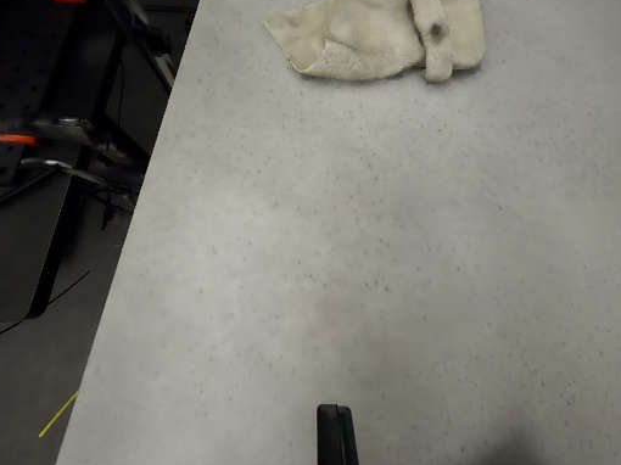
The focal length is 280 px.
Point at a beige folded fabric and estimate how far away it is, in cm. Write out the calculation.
Location: (382, 39)
Edges: (283, 53), (480, 1)
Apparent span = sqrt((480 - 283)^2 + (53 - 1)^2) = 204 px
Real span: about 21.8 cm
Depth = focal length * real span / apparent span = 280 * 21.8 / 204 = 29.9 cm
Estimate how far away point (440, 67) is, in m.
0.286
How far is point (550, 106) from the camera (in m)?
0.308
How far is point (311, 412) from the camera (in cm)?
20.0
